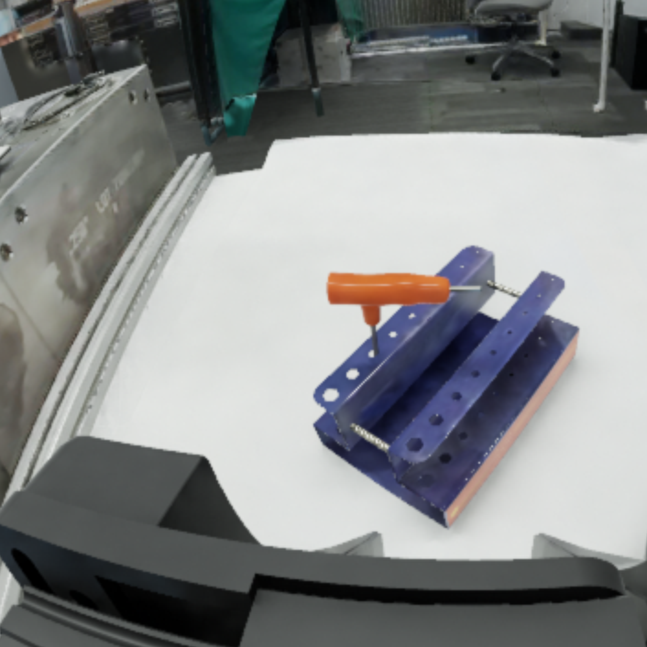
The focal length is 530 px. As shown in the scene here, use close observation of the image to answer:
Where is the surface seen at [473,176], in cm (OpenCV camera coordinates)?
(18.7, -18.7, 63.5)

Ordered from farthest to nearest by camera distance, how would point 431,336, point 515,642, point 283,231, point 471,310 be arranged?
point 283,231 > point 471,310 > point 431,336 > point 515,642

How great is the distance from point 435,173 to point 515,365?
35.9 centimetres

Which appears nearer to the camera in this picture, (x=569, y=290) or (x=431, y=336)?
(x=431, y=336)

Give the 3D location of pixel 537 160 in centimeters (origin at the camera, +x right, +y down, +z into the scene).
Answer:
(27.6, -21.5, 63.1)

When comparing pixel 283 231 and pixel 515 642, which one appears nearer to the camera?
pixel 515 642

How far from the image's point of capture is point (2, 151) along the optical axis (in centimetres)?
48.2

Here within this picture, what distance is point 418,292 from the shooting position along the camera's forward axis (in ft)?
0.990

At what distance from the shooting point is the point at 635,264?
0.466m

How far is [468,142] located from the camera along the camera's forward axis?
68.9 cm

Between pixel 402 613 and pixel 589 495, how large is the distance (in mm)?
357

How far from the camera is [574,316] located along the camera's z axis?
44.3 cm

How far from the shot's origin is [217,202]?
726 mm

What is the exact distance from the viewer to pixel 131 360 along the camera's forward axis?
541mm

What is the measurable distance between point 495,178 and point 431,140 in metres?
0.138

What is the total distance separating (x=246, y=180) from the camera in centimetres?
75.3

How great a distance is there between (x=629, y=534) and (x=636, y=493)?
0.032 metres
